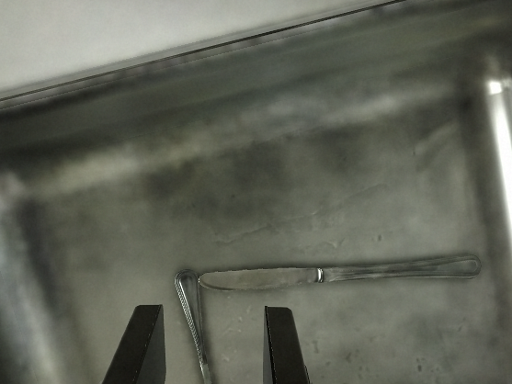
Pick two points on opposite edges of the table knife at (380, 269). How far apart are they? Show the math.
Actual size ≈ 22.1 cm
Edge pixels: (198, 279), (481, 265)
Apparent size = √((481 − 198)² + (279 − 265)²) = 283 px
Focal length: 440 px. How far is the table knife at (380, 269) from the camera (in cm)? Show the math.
Depth = focal length × actual size ÷ apparent size = 440 × 22.1 ÷ 283 = 34.4 cm
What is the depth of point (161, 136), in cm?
31.5
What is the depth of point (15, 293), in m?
0.321
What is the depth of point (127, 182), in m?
0.327
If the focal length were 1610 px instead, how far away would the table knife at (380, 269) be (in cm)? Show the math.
Depth = focal length × actual size ÷ apparent size = 1610 × 22.1 ÷ 283 = 125.7 cm
